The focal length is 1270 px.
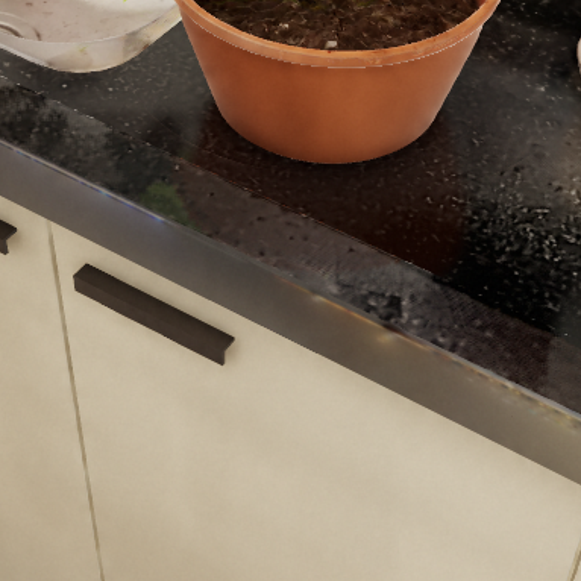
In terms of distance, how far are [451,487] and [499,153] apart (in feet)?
0.710

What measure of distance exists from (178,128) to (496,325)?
10.32 inches

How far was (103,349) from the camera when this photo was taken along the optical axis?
3.052 ft

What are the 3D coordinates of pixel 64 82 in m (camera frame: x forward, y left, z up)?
(0.857, 0.151, 0.139)

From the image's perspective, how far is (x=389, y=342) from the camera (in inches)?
27.44

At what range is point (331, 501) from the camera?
0.890 m

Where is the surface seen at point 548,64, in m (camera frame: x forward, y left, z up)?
(0.886, -0.184, 0.161)

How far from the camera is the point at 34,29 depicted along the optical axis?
125.6cm

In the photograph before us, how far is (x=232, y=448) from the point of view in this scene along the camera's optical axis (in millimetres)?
918

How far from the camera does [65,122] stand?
0.799 m

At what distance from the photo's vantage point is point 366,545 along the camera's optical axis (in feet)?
2.959

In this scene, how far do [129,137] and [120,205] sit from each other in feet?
0.184

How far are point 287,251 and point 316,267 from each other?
0.021 metres

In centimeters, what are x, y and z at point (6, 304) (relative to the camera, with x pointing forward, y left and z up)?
(96.7, 21.0, -0.9)

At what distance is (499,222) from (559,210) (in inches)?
1.61

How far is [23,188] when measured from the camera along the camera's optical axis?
2.640 feet

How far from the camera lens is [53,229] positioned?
2.836 feet
